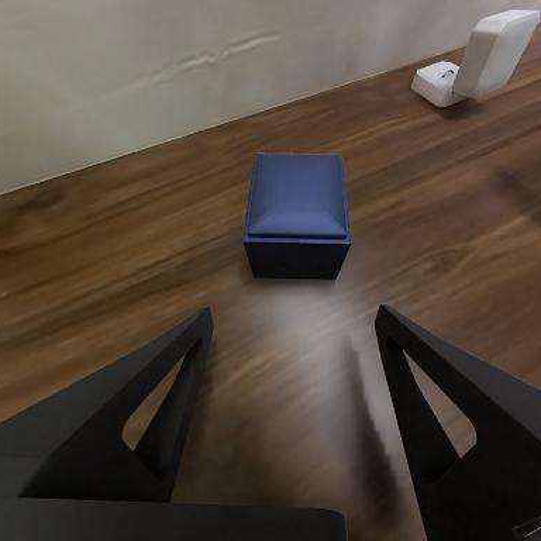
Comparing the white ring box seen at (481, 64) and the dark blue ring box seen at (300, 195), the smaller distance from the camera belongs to the dark blue ring box.
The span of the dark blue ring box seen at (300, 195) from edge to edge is 5.7cm.
